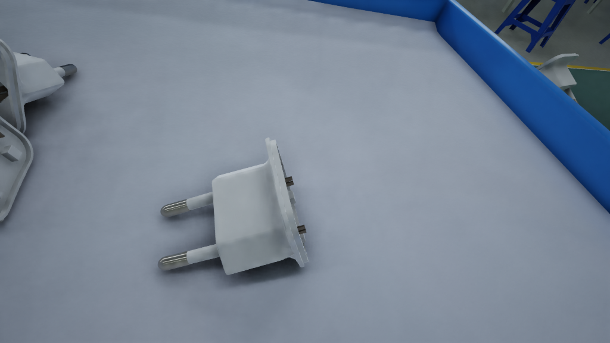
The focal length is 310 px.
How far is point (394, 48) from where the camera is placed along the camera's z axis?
8.95 inches

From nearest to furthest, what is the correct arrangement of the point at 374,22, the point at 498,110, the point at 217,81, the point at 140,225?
the point at 140,225 → the point at 217,81 → the point at 498,110 → the point at 374,22

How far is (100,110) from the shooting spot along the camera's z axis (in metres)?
0.12

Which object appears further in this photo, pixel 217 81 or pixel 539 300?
pixel 217 81

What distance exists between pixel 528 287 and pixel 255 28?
192 mm

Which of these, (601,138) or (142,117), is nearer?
(142,117)

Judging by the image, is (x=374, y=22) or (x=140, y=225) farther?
(x=374, y=22)

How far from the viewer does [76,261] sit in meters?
0.09

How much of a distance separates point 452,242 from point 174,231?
0.332 ft

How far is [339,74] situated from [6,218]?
15.9 centimetres

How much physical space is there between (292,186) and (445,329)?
7.0cm

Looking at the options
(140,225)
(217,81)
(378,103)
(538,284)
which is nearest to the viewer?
(140,225)

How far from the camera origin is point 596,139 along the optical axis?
165mm

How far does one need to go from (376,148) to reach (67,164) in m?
0.12

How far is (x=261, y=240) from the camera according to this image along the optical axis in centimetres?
8.4

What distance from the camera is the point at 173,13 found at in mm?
182

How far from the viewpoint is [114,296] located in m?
0.08

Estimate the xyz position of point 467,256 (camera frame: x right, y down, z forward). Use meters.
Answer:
(0.062, 0.032, 0.119)

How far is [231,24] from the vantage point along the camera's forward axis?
191 mm

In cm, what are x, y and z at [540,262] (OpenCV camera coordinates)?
(9.4, 3.6, 12.5)

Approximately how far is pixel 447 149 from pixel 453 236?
5.4 cm

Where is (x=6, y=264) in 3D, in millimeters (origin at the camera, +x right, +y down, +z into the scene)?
(-78, 24, 82)

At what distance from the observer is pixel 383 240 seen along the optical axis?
114 mm
